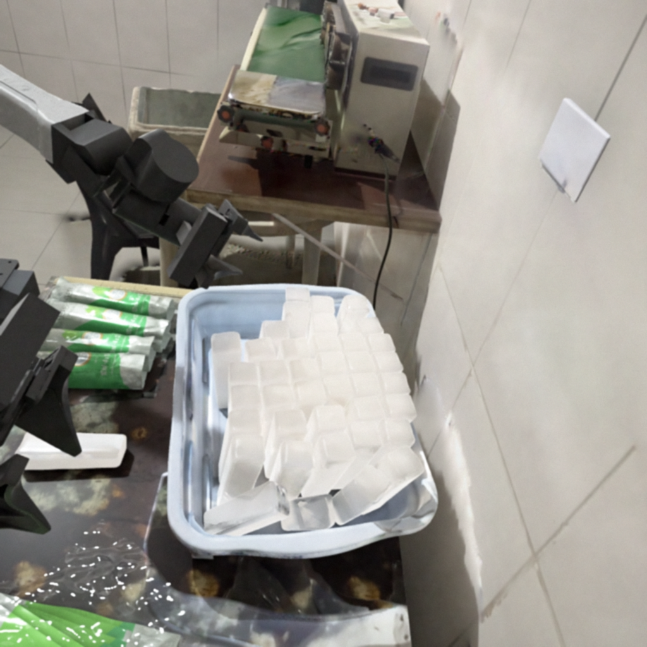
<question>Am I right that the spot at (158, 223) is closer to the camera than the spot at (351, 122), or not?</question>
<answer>Yes.</answer>
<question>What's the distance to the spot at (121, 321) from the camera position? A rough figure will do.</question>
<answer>About 86 cm.</answer>
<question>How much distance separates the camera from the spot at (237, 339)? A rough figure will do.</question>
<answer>About 73 cm.</answer>
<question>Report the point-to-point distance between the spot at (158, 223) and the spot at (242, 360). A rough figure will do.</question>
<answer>About 33 cm.</answer>
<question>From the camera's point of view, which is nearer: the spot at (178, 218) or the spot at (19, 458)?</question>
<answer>The spot at (19, 458).</answer>
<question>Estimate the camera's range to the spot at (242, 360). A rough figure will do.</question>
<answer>About 89 cm.</answer>
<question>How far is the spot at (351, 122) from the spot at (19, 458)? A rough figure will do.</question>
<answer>About 87 cm.</answer>
